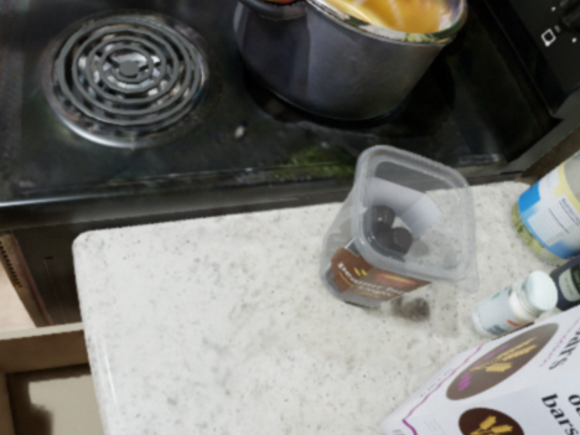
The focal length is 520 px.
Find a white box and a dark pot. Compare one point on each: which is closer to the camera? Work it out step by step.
White box: at (552, 387), depth ≈ 27.2 cm
Dark pot: at (312, 77), depth ≈ 48.3 cm
Comparison: 27.2 < 48.3
Closer to the camera: white box
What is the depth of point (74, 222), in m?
0.423
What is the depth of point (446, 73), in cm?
67.2
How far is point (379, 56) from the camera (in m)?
0.453
